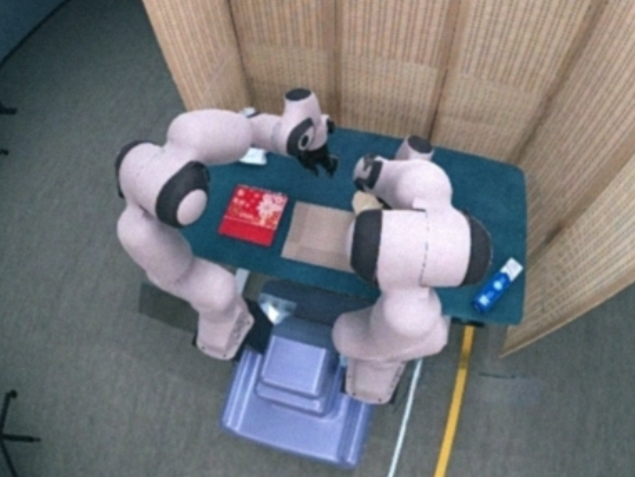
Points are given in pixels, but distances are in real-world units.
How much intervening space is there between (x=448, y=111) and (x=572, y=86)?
60.1 cm

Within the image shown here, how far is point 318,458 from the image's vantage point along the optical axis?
4.175 feet

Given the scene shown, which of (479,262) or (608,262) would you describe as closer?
(479,262)

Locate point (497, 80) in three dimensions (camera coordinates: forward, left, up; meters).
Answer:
(1.363, -0.776, 0.692)

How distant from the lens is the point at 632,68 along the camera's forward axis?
81.1cm

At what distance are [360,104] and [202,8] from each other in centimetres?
88.6

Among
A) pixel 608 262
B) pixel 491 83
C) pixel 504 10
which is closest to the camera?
pixel 608 262

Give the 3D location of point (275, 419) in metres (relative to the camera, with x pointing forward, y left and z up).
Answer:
(1.347, 0.177, -0.724)

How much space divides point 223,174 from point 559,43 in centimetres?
148.9

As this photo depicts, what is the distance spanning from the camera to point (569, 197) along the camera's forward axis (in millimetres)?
1337

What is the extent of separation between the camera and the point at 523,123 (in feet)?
5.05

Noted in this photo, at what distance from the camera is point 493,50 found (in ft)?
4.04

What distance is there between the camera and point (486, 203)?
4.306ft

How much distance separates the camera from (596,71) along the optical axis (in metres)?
1.00

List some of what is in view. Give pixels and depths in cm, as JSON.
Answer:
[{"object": "blue toothpaste box", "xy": [493, 291], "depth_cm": 111.0}, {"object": "red desk calendar", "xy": [245, 217], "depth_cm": 133.9}]

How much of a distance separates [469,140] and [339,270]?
1.06m

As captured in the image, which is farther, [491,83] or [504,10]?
[491,83]

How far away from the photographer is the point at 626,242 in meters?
0.84
